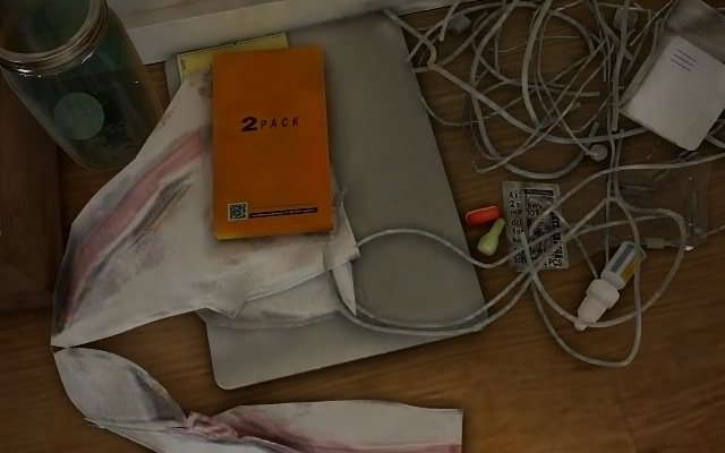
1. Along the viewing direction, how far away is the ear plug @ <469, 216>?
About 62.1 centimeters.
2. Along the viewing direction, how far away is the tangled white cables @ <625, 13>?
About 61.5 centimeters.
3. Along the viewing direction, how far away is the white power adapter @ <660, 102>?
About 61.7 centimeters.
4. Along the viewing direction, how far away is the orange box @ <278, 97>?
About 63.8 centimeters.
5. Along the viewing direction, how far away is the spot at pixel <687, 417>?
About 56.7 centimeters.
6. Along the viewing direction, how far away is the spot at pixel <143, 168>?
About 61.6 centimeters.
